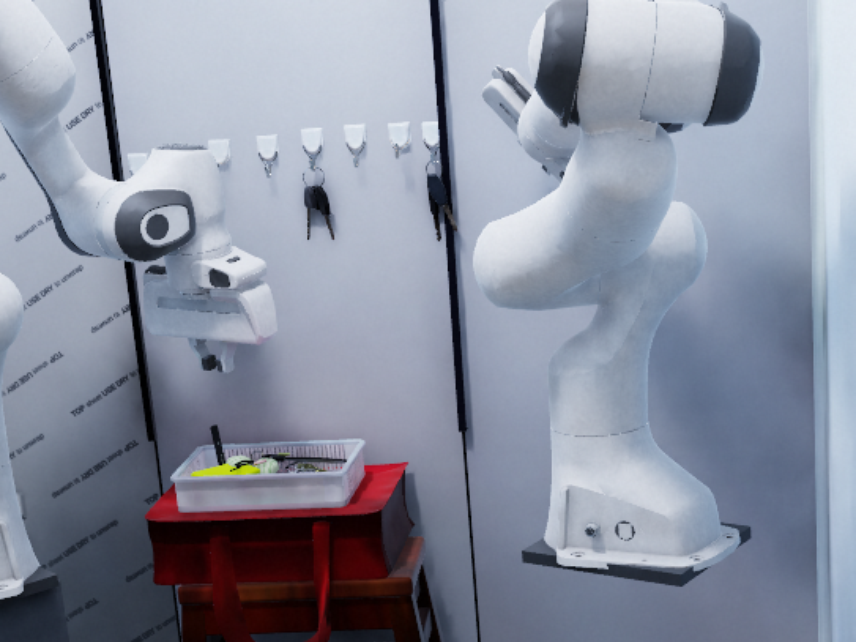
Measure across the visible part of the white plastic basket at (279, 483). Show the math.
True span ≈ 25.9 cm
Opposite edges: (170, 480), (363, 472)
Span in pixels = √((363 − 170)² + (480 − 472)²) = 193 px
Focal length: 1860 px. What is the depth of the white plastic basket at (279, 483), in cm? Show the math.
Distance from the camera = focal length × true span / span in pixels = 1860 × 25.9 / 193 = 249.6 cm
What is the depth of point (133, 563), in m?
2.686
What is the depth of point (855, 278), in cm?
181.9
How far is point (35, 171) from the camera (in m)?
2.289
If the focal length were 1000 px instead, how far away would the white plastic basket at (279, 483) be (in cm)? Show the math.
Distance from the camera = focal length × true span / span in pixels = 1000 × 25.9 / 193 = 134.2 cm
